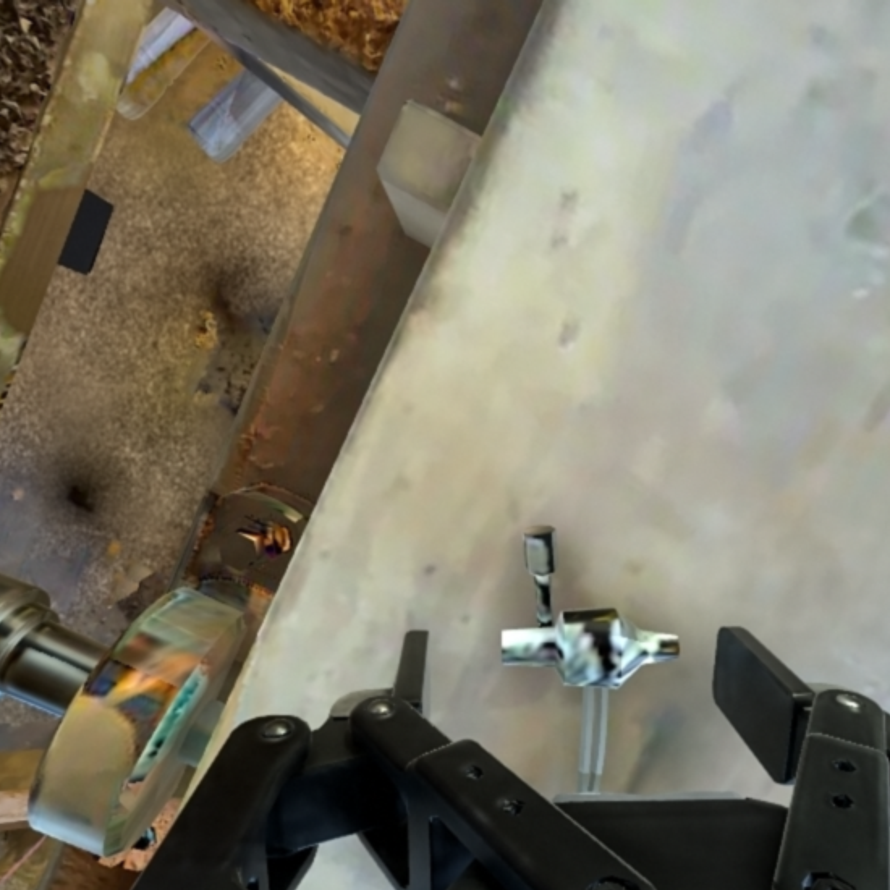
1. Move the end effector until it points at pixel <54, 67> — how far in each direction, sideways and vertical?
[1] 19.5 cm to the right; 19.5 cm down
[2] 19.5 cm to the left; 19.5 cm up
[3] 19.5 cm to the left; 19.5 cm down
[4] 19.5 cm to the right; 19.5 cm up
[2]
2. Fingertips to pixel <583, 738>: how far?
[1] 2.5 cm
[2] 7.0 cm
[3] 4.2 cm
[3]
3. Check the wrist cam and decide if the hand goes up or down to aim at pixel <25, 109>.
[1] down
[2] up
[2]
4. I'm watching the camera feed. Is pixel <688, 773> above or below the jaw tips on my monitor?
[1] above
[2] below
[2]
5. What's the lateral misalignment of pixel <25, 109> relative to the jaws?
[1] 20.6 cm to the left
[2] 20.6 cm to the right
[1]
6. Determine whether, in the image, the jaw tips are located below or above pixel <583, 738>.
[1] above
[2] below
[1]
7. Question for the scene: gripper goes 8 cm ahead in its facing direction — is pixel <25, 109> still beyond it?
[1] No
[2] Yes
[2]
